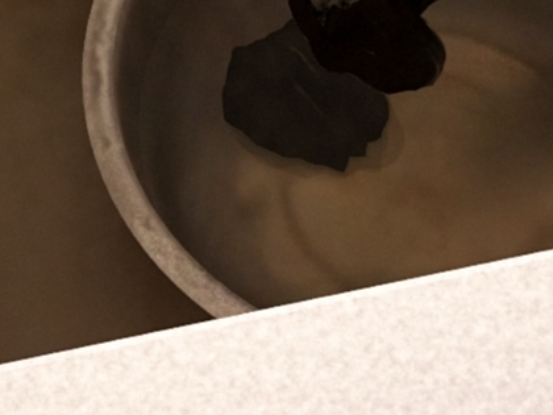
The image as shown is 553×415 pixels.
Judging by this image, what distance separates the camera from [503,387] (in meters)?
1.19

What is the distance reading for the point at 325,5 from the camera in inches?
82.27

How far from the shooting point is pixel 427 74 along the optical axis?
2131mm

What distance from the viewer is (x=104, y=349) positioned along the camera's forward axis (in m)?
1.19

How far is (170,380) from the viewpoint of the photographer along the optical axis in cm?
118.2

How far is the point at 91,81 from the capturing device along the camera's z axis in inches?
83.40
